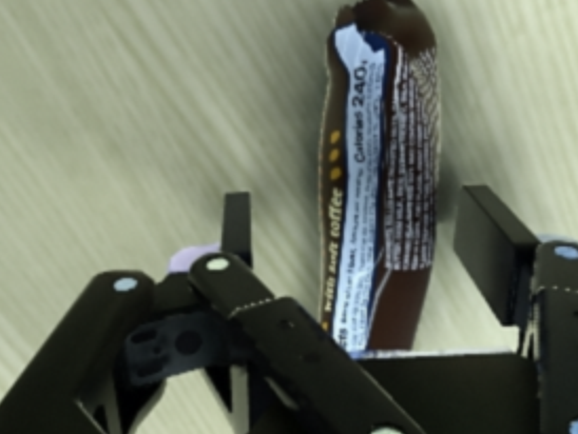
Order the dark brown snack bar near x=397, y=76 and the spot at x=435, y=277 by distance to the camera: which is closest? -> The dark brown snack bar near x=397, y=76
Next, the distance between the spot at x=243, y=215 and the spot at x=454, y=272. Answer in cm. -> 7.9 centimeters
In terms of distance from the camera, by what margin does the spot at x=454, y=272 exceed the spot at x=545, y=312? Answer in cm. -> 9.2 centimeters
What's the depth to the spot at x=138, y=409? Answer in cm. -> 11.6 centimeters
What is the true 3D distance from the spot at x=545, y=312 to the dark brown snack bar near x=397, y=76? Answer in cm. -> 6.4 centimeters
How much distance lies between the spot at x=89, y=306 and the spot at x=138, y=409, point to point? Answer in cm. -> 2.4 centimeters
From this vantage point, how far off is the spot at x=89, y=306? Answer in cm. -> 10.8 centimeters
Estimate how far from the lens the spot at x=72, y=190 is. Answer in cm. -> 17.4 centimeters
